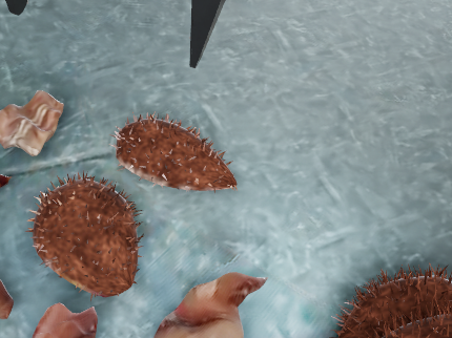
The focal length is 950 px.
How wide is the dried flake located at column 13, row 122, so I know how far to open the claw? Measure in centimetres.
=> I'd say 1.9 centimetres.
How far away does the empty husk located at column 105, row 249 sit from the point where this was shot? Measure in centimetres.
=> 27.8 centimetres from the camera.
